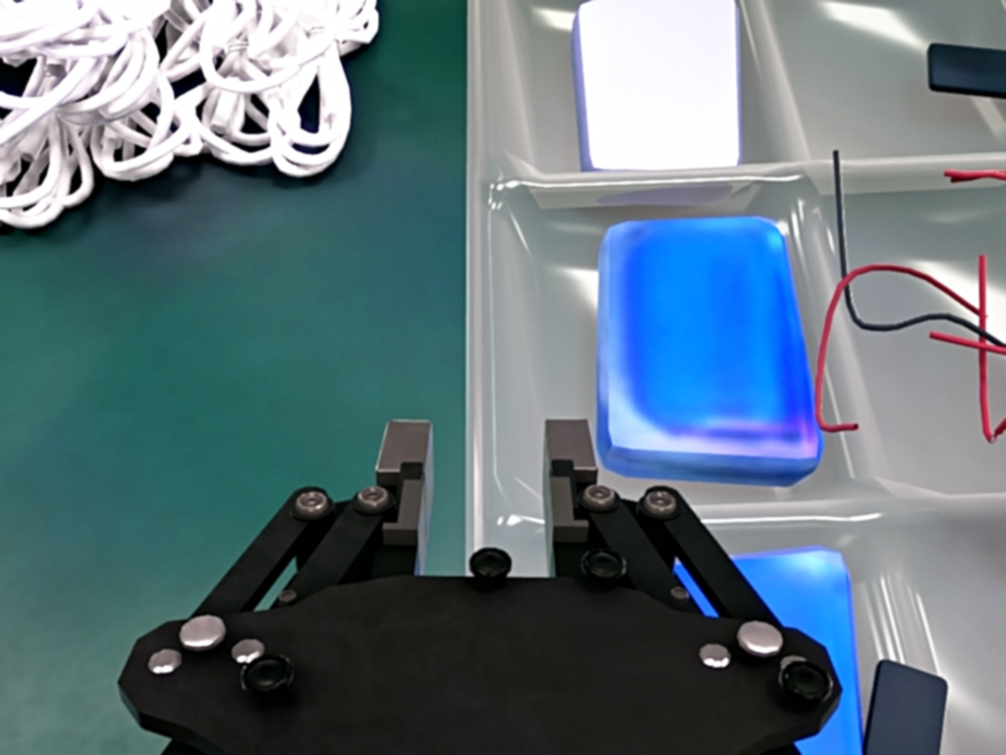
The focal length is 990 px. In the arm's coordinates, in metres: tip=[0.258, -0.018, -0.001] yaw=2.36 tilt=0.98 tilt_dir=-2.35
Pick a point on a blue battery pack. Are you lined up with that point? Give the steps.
Blue battery pack: at (732, 319)
Where the gripper would land, going straight down: (491, 511)
Offset right in the picture ≈ 0.062 m
Offset up in the picture ≈ 0.056 m
Picture right, in the arm's axes = (cos(yaw), sin(yaw)) = (cos(2.36), sin(2.36)) = (-0.710, 0.704)
Picture up, in the arm's axes = (-sin(yaw), cos(yaw)) = (-0.704, -0.710)
Move = offset right × picture right + offset up × picture up = 0.062 × (-0.710, 0.704) + 0.056 × (-0.704, -0.710) = (-0.083, 0.004) m
Goal = tip + move = (0.258, -0.018) + (-0.083, 0.004) = (0.175, -0.014) m
Length of the move = √((-0.083)² + 0.004²) = 0.083 m
Lined up (within 0.02 m)? 0.083 ≥ 0.02, so no
